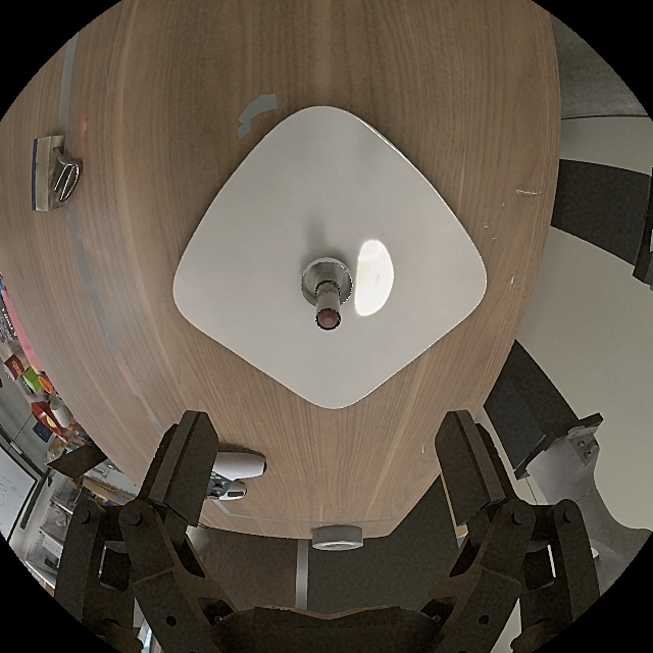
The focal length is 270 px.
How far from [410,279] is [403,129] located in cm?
11.8

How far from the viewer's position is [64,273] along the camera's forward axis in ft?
0.65

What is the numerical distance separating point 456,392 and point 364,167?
0.861 ft

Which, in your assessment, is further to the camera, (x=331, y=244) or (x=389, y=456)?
(x=389, y=456)

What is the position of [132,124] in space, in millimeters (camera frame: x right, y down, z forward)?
(-162, -168, 132)

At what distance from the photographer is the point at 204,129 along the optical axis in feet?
0.48

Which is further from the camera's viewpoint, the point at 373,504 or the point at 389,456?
the point at 373,504

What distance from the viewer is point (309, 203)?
0.17 meters

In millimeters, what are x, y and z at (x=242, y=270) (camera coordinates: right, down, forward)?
(-66, -44, 199)

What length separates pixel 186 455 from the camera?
0.216ft

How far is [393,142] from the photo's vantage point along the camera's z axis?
0.509 ft

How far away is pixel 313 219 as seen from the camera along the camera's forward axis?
0.597 ft

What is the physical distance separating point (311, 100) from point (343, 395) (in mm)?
254

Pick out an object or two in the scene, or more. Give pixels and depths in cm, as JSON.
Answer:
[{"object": "white square plate", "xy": [402, 232], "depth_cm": 18.4}, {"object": "gray tape roll", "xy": [351, 540], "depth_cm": 52.4}]

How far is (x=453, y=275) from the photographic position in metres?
0.19

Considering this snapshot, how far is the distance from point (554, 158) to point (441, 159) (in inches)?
4.96

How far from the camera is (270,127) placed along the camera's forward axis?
149mm

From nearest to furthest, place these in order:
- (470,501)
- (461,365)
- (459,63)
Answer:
1. (470,501)
2. (459,63)
3. (461,365)
